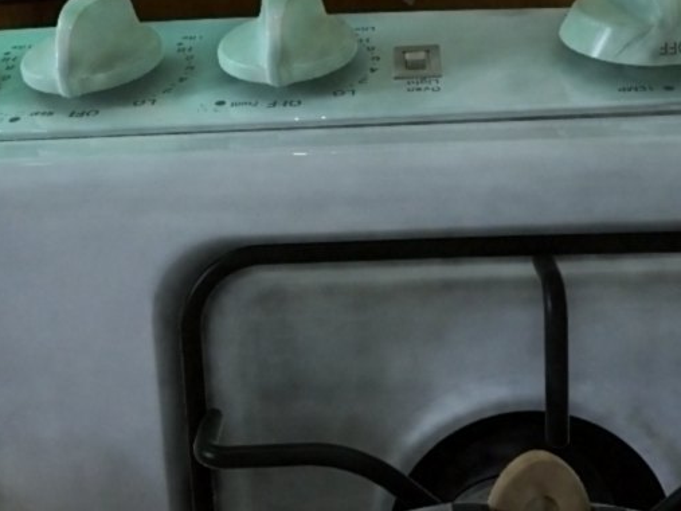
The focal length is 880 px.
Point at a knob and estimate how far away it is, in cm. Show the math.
Position in the image: (89, 36)
Edges: (21, 60), (150, 26)
Size in the image = sqrt((150 - 21)**2 + (60 - 26)**2) = 133 px
Real size ~ 4.8 cm
Depth = focal length * real size / size in the image = 880 * 4.8 / 133 = 31.8 cm
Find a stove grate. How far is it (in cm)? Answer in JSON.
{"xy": [277, 253], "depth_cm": 27.4}
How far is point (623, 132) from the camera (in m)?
0.276
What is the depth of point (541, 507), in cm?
15.4
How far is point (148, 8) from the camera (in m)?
1.180
